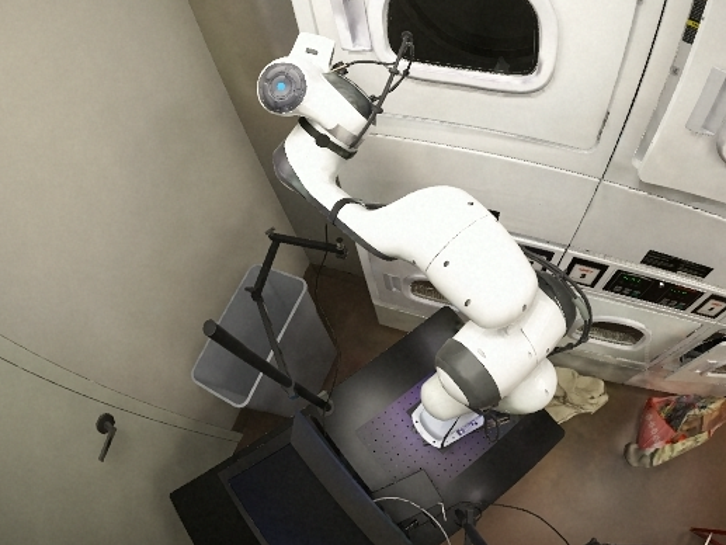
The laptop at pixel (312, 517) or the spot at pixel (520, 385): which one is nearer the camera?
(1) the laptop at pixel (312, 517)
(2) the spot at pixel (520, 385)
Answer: (2)
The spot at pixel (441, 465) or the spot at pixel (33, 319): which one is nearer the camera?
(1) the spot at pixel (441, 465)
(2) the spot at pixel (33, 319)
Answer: (2)
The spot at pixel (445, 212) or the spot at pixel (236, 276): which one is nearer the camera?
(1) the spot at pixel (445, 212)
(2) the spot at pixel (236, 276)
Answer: (1)
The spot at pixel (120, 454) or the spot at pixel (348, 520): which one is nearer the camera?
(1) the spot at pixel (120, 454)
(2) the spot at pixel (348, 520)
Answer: (2)
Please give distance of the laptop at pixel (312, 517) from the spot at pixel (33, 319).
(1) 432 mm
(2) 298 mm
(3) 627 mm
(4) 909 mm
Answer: (4)
